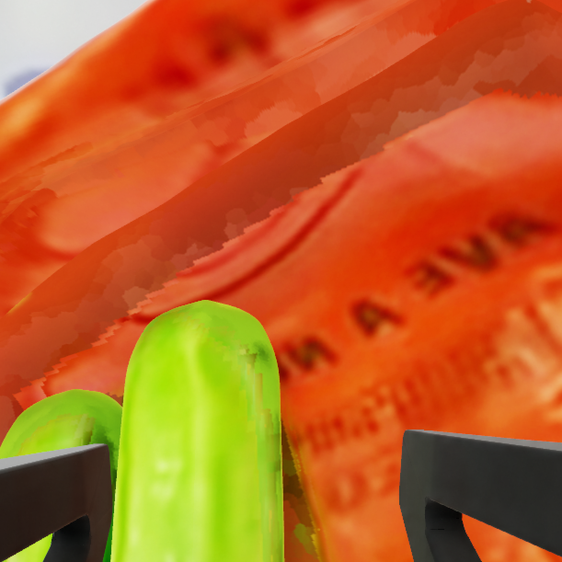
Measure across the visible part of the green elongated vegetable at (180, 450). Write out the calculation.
Actual span ~ 4.2 cm
Endpoints: (118, 450), (281, 450)
Apparent span = 281 - 118 = 163 px
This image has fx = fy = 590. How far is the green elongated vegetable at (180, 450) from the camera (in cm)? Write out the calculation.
Distance from the camera = focal length * actual span / apparent span = 590 * 4.2 / 163 = 15.2 cm
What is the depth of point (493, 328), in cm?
16.1
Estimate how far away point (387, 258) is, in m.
0.18
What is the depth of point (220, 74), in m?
0.11
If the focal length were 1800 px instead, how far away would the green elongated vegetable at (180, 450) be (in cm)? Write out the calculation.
Distance from the camera = focal length * actual span / apparent span = 1800 * 4.2 / 163 = 46.4 cm
